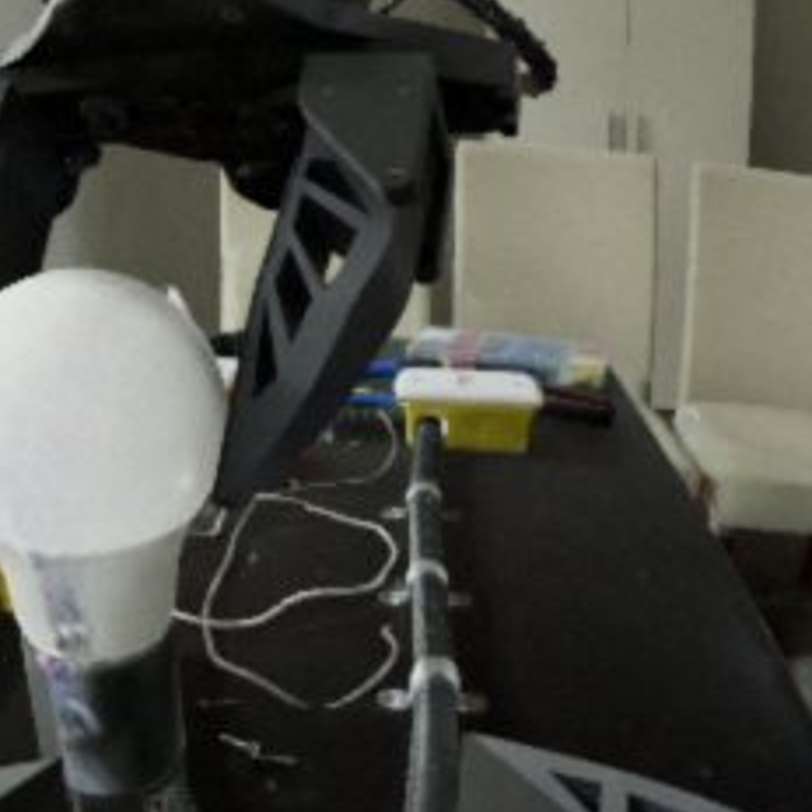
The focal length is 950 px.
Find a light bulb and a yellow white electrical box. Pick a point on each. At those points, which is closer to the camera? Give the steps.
Light bulb: pixel (22, 400), depth ≈ 15.5 cm
Yellow white electrical box: pixel (477, 400), depth ≈ 72.3 cm
Depths: 15.5 < 72.3
Answer: light bulb
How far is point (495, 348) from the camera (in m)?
0.96
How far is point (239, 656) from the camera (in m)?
0.49
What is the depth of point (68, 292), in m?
0.16
